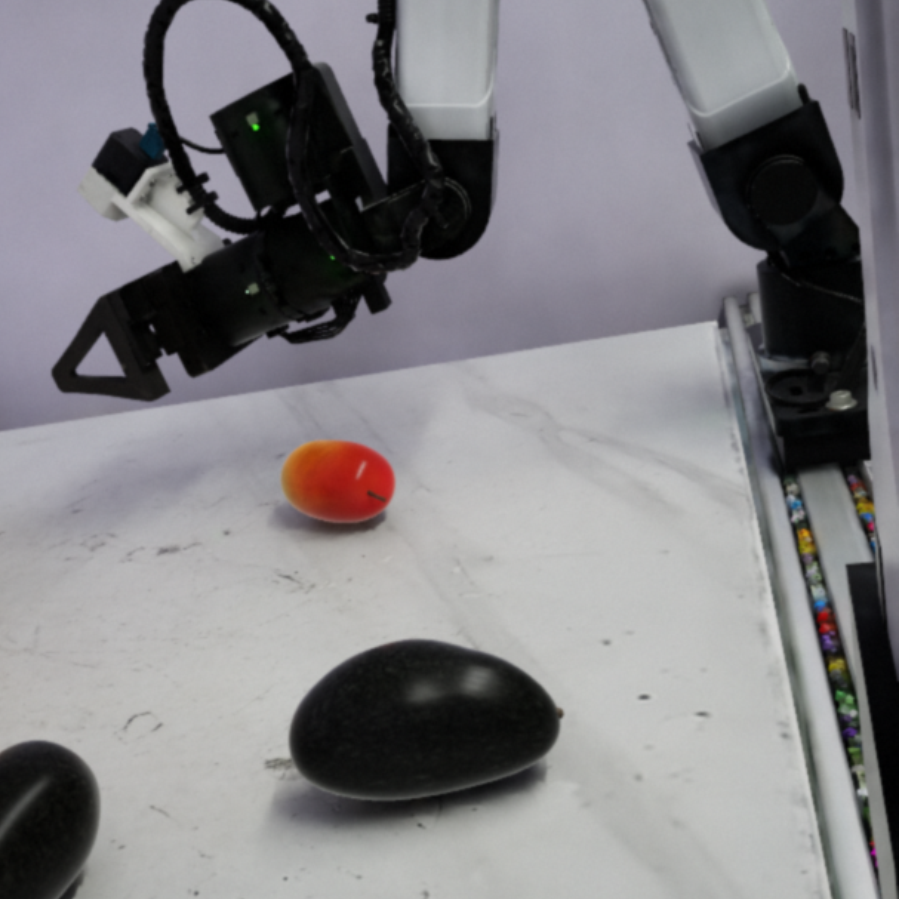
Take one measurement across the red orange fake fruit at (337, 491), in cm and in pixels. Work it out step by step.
Real size ~ 4.6 cm
Edge pixels: (337, 439), (337, 522)
Size in the image = 522 - 439 = 83 px
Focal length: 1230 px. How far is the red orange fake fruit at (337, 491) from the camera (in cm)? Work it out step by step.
Distance = focal length * real size / size in the image = 1230 * 4.6 / 83 = 68.2 cm
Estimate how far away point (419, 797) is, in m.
0.436
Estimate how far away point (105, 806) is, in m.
0.477
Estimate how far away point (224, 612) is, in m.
0.627
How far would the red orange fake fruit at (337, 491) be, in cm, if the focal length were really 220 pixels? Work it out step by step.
Distance = focal length * real size / size in the image = 220 * 4.6 / 83 = 12.2 cm
